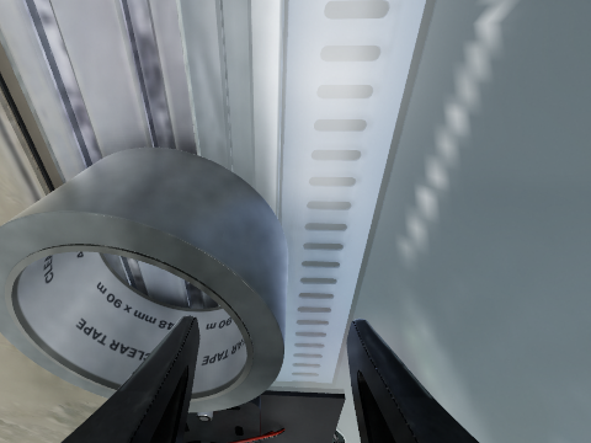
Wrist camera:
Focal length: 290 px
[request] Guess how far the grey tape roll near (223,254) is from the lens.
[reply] 71 mm
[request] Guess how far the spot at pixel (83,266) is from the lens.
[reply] 113 mm
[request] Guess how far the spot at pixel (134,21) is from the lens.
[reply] 84 mm
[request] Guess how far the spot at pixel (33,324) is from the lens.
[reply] 90 mm
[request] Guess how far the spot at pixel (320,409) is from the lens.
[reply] 206 mm
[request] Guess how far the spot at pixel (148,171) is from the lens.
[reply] 81 mm
